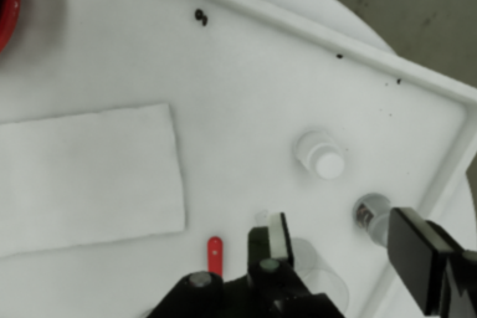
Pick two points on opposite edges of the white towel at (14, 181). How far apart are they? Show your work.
Actual span ≈ 14.3 cm
Edge pixels: (7, 123), (24, 253)
Span in pixels = sqrt((24 - 7)^2 + (253 - 123)^2) = 131 px
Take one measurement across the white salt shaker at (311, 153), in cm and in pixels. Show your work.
Actual span ≈ 3.7 cm
Edge pixels: (301, 162), (331, 138)
Span in pixels = sqrt((331 - 301)^2 + (162 - 138)^2) = 38 px
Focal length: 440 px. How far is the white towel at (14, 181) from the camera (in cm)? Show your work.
Distance from the camera = focal length * actual span / span in pixels = 440 * 14.3 / 131 = 48.0 cm
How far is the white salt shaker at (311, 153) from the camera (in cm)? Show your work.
Distance from the camera = focal length * actual span / span in pixels = 440 * 3.7 / 38 = 42.8 cm
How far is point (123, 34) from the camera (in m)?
0.417
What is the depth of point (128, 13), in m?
0.411
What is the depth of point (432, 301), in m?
0.130
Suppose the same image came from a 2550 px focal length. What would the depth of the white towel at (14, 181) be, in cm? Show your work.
Distance from the camera = focal length * actual span / span in pixels = 2550 * 14.3 / 131 = 278.4 cm
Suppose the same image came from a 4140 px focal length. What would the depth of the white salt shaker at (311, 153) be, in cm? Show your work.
Distance from the camera = focal length * actual span / span in pixels = 4140 * 3.7 / 38 = 403.1 cm
